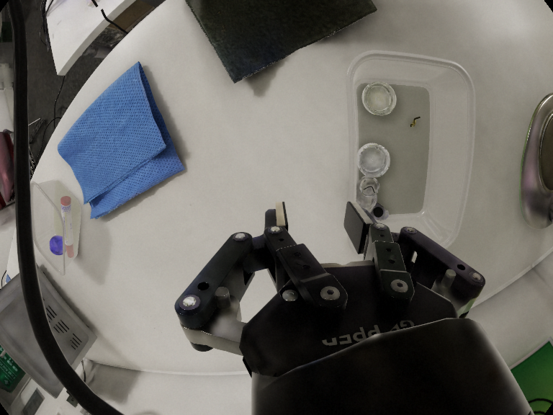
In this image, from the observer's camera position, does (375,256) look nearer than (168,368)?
Yes

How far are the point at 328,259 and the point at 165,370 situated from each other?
57.1cm

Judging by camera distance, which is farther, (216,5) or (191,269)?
(191,269)

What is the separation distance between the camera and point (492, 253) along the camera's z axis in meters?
0.23

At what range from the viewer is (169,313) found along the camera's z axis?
349 mm

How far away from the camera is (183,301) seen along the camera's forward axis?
7.3 centimetres

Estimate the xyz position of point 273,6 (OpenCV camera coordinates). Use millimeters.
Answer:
(-2, -185, 159)

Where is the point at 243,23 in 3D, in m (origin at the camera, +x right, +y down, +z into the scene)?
(-0.030, -0.168, 0.165)

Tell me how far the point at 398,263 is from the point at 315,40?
0.636 feet

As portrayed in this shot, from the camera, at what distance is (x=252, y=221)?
0.26 metres

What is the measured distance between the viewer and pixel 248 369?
67 millimetres

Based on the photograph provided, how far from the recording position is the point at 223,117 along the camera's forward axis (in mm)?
213

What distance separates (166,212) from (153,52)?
7.41 inches

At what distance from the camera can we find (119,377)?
0.50 metres

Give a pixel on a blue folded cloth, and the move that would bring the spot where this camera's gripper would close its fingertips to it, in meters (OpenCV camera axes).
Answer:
[130,122], offset (-0.189, -0.098, 0.041)

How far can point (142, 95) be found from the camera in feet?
0.64

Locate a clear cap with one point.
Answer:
(372,96)

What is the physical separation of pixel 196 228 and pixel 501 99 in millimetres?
401

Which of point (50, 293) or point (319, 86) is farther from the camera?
point (50, 293)
